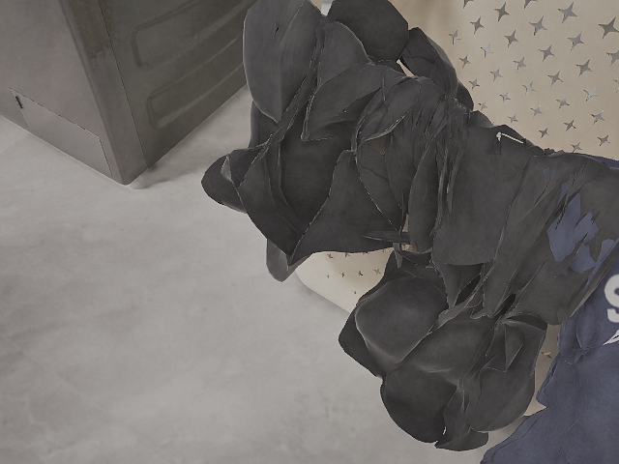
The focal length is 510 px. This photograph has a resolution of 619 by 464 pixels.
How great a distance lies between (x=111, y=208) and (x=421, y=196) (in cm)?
46.9

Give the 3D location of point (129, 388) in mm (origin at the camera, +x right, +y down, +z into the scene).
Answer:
(-186, 161, 525)

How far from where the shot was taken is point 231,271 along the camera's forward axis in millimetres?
611

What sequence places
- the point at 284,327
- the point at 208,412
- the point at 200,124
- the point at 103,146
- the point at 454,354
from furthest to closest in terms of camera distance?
the point at 200,124 → the point at 103,146 → the point at 284,327 → the point at 208,412 → the point at 454,354

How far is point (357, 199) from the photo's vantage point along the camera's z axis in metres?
0.37

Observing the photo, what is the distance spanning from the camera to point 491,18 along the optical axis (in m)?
0.49

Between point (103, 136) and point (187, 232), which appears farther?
point (187, 232)

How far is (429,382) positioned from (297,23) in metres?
0.31

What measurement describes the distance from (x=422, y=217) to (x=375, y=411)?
28.4 centimetres

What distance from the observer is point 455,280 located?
334mm

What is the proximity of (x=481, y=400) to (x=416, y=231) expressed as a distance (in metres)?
0.17

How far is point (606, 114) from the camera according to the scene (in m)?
0.49

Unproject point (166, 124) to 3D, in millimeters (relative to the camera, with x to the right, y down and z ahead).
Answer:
(-186, -141, 663)

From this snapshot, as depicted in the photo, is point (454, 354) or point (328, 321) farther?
point (328, 321)

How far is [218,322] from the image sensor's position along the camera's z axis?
57.2 cm

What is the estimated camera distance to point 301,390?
0.54m

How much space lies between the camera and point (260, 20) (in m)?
0.32
